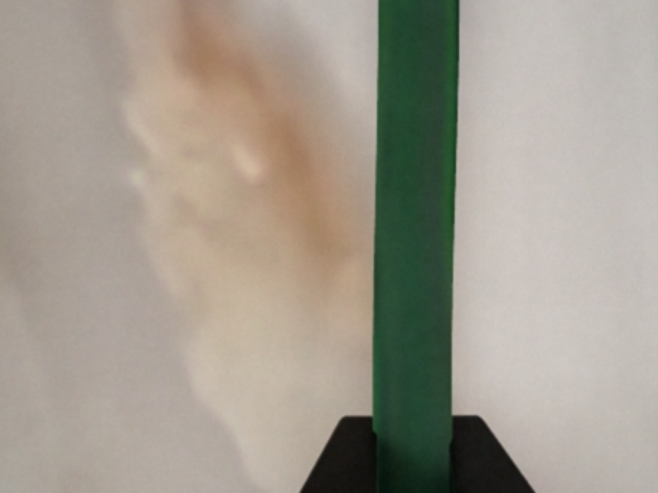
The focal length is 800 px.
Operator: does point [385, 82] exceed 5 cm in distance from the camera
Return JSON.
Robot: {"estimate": true}
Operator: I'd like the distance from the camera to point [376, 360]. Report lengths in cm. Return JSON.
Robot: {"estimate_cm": 8.7}
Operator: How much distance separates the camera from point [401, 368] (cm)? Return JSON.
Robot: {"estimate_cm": 8.7}
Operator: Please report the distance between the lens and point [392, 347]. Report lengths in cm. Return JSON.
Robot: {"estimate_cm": 8.7}
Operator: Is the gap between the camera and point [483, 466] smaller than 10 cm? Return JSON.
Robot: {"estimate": true}
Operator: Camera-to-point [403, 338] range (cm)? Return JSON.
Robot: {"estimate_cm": 8.7}
